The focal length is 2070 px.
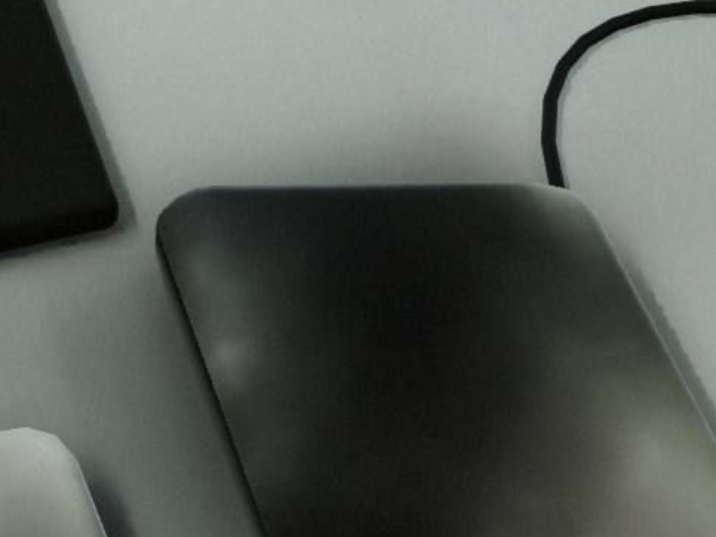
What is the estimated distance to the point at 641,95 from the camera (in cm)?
48.8

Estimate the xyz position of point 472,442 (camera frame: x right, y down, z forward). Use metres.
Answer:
(0.021, 0.032, 0.379)

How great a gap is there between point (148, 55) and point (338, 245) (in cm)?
10.7

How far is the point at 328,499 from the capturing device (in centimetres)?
37.0

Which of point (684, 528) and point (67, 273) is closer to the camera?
point (684, 528)

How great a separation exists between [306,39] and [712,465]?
0.179 meters

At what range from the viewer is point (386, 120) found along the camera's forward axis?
48.4 cm

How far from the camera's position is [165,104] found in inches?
19.29

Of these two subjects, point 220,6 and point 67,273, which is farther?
point 220,6

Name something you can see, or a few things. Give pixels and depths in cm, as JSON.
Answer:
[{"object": "dark grey slab", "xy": [469, 457], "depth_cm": 37.6}]

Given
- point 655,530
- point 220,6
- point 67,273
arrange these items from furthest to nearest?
1. point 220,6
2. point 67,273
3. point 655,530

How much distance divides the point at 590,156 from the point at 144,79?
0.109 meters

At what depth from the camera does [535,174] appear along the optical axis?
0.468 metres

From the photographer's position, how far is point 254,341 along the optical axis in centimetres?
40.0

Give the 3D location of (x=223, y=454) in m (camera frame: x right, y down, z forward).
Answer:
(-0.026, 0.036, 0.397)

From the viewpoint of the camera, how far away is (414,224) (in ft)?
1.389

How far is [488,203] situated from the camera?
428 mm

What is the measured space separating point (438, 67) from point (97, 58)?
3.25 inches
